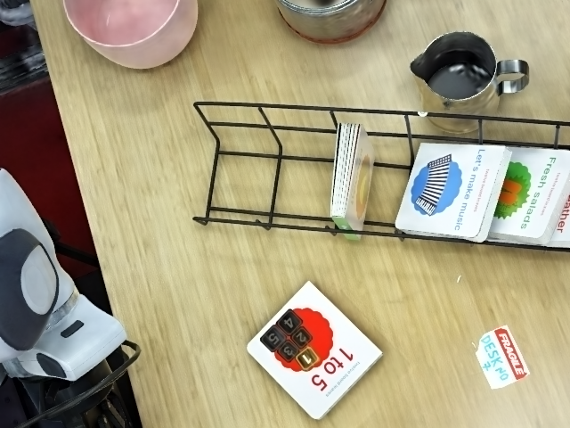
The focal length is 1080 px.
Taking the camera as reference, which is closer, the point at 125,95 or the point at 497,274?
the point at 497,274

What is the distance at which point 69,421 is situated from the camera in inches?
37.66

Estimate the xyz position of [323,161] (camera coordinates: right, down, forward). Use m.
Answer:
(0.039, -0.052, 1.078)

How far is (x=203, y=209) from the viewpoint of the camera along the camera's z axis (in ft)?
3.60

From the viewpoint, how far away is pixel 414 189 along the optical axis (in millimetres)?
1033

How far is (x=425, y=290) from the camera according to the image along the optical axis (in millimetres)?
1031

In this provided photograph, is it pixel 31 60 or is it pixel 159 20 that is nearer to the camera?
pixel 159 20

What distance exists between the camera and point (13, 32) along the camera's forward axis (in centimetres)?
205.7

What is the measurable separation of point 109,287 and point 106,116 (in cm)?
18.4

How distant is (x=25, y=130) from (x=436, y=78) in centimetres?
112.5

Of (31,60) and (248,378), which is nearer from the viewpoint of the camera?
(248,378)

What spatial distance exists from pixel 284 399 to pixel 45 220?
1.265ft

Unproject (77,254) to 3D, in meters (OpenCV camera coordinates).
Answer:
(-0.261, 0.051, 1.360)

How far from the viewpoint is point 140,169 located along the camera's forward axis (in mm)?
1120

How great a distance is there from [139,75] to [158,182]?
0.12 metres

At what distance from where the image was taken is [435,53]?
3.375 ft

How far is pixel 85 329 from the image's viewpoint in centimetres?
91.1
